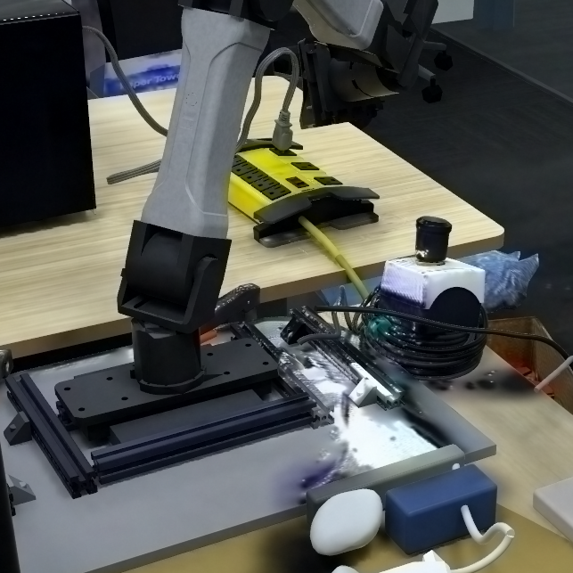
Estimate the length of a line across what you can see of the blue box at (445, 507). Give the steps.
Real size ≈ 9.9 cm
Edge pixels: (384, 527), (497, 491)
Size in pixels = √((497 - 384)² + (527 - 491)²) = 119 px
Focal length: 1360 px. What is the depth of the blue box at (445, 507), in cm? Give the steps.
Distance from the camera = focal length · real size / size in pixels = 1360 · 9.9 / 119 = 113.1 cm
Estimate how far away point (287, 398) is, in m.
1.263
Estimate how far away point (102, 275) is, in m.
1.529
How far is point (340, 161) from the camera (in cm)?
186.0
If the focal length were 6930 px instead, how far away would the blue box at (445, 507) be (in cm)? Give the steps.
Distance from the camera = focal length · real size / size in pixels = 6930 · 9.9 / 119 = 576.5 cm
